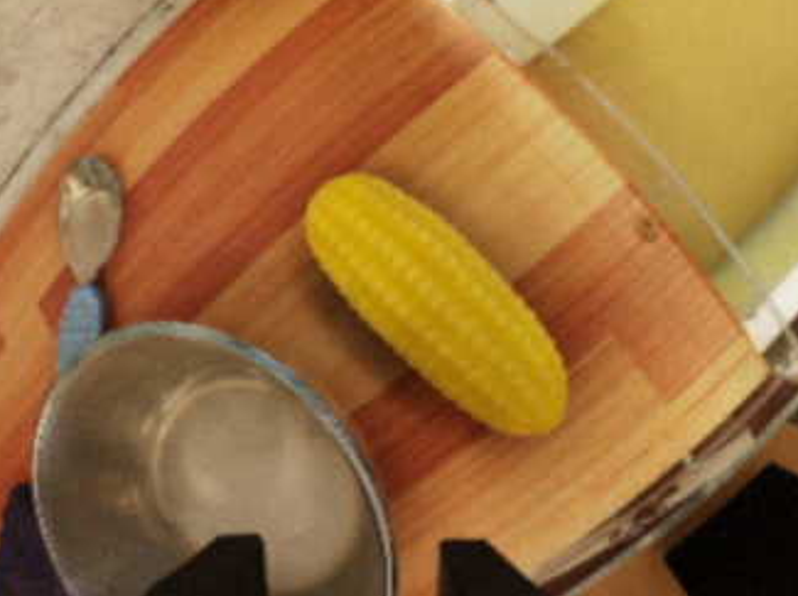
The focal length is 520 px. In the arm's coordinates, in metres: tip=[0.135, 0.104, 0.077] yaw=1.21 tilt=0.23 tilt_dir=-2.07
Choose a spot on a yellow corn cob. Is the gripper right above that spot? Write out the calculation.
Yellow corn cob: pixel (374, 248)
Spot straight below the gripper: (382, 536)
Gap right in the picture ≈ 0.001 m
Gap up in the picture ≈ 0.077 m
Picture right, in the arm's axes = (cos(yaw), sin(yaw)) = (cos(1.21), sin(1.21)) = (0.353, 0.936)
Picture up, in the arm's axes = (-sin(yaw), cos(yaw)) = (-0.936, 0.353)
Move = gap right * picture right + gap up * picture up = 0.001 * (0.353, 0.936) + 0.077 * (-0.936, 0.353) = (-0.072, 0.028) m
Target = tip + move = (0.135, 0.104) + (-0.072, 0.028) = (0.063, 0.132) m
Distance to move = sqrt((-0.072)^2 + 0.028^2) = 0.077 m
Lined up (within 0.02 m)? 0.077 >= 0.02, so no
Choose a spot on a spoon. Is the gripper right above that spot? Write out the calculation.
Spoon: pixel (82, 202)
Spot straight below the gripper: (382, 536)
Gap right in the picture ≈ -0.125 m
Gap up in the picture ≈ 0.107 m
Picture right, in the arm's axes = (cos(yaw), sin(yaw)) = (cos(1.21), sin(1.21)) = (0.353, 0.936)
Picture up, in the arm's axes = (-sin(yaw), cos(yaw)) = (-0.936, 0.353)
Move = gap right * picture right + gap up * picture up = -0.125 * (0.353, 0.936) + 0.107 * (-0.936, 0.353) = (-0.144, -0.079) m
Target = tip + move = (0.135, 0.104) + (-0.144, -0.079) = (-0.009, 0.025) m
Distance to move = sqrt((-0.144)^2 + (-0.079)^2) = 0.164 m
Lined up (within 0.02 m)? 0.164 >= 0.02, so no
